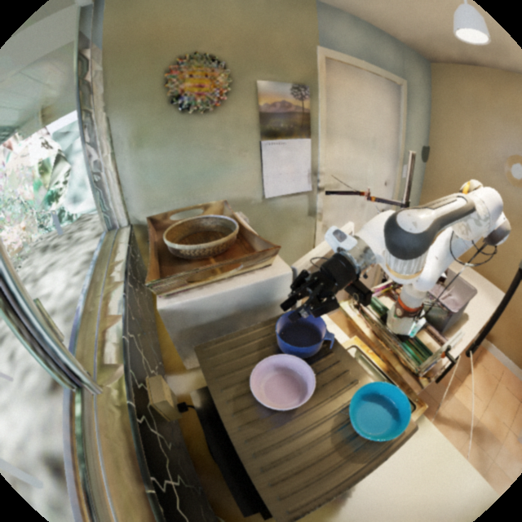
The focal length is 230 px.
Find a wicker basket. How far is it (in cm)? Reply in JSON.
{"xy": [193, 242], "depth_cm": 77.2}
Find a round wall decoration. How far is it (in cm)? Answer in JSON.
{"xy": [189, 73], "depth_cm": 70.3}
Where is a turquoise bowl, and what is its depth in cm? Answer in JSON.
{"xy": [377, 406], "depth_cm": 33.0}
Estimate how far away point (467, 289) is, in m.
0.838
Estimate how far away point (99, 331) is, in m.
0.413
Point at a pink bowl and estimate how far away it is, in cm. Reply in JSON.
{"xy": [280, 371], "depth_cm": 42.0}
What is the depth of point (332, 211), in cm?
148.2
